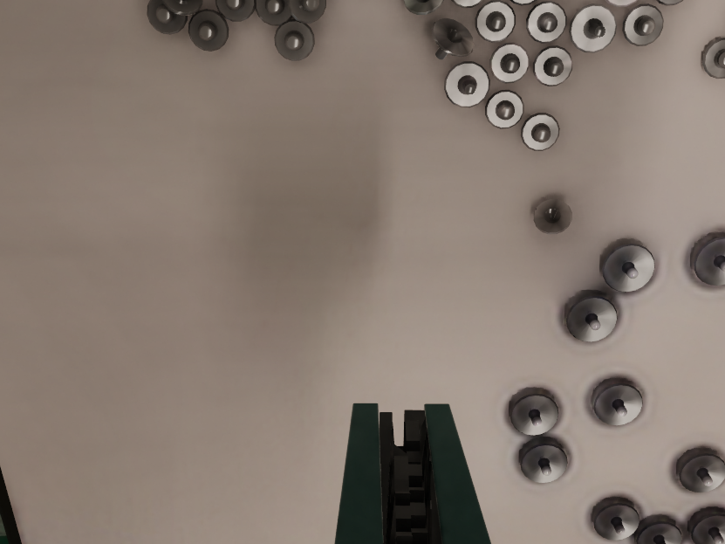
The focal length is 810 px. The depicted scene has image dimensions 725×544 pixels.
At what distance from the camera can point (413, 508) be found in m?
0.11

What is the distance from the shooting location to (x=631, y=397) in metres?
0.20

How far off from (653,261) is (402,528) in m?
0.11

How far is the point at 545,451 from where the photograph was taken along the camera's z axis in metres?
0.21

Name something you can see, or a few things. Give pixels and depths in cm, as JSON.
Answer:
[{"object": "metal snap cap", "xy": [607, 405], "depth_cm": 20.3}, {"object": "snap stud", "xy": [717, 54], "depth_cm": 17.1}]

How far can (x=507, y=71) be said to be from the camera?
171mm

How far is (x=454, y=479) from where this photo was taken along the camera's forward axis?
0.367ft

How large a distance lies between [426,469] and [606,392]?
0.332ft

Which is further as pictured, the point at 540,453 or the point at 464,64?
the point at 540,453

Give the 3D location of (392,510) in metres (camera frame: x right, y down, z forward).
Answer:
(0.004, 0.032, 0.108)

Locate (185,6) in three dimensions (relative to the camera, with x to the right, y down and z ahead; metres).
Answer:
(-0.036, -0.054, 0.165)

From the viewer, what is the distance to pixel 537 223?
0.18 m

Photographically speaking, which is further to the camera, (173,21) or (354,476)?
(173,21)

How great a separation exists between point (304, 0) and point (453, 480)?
0.10 meters

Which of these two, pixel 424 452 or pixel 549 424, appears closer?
pixel 424 452

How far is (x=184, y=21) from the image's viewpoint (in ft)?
0.56

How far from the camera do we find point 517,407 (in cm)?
20.3

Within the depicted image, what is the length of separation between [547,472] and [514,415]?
0.057 ft
